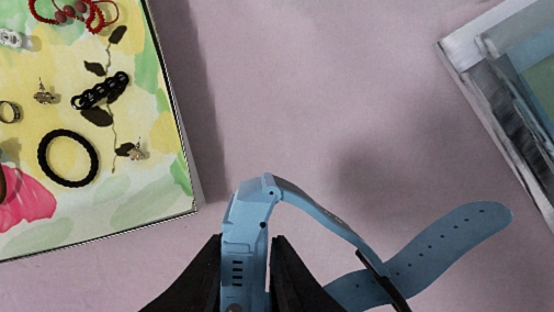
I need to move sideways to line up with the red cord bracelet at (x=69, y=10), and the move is 15 cm left.
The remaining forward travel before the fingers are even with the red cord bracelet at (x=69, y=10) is 17 cm.
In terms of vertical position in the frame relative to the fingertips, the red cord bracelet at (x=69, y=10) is further up.
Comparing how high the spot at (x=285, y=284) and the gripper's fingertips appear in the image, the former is lower.
